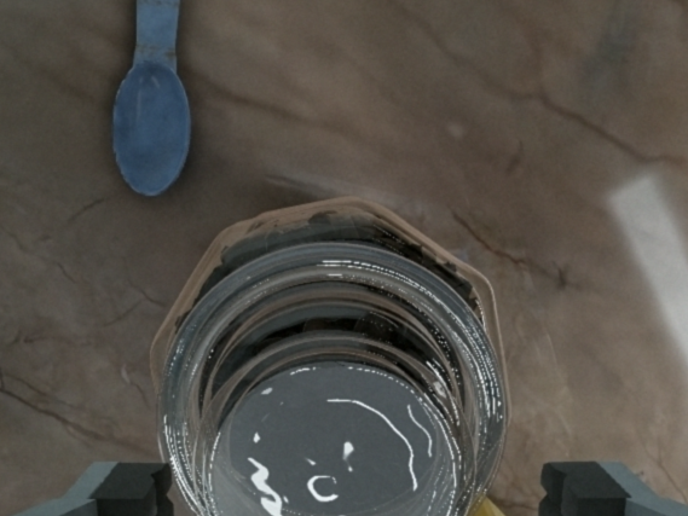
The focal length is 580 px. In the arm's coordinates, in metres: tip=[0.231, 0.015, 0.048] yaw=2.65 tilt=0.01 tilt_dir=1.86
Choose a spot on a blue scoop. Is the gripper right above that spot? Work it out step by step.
Blue scoop: pixel (161, 152)
Going straight down, the gripper lands at: (354, 479)
Gap right in the image ≈ -0.085 m
Gap up in the image ≈ 0.078 m
Image right, in the arm's axes = (cos(yaw), sin(yaw)) = (cos(2.65), sin(2.65)) = (-0.882, 0.472)
Image up, in the arm's axes = (-sin(yaw), cos(yaw)) = (-0.472, -0.882)
Move = gap right * image right + gap up * image up = -0.085 * (-0.882, 0.472) + 0.078 * (-0.472, -0.882) = (0.038, -0.109) m
New position = tip + move = (0.231, 0.015) + (0.038, -0.109) = (0.269, -0.094) m
Distance to move = sqrt(0.038^2 + (-0.109)^2) = 0.115 m
Lined up (within 0.02 m)? 0.115 >= 0.02, so no
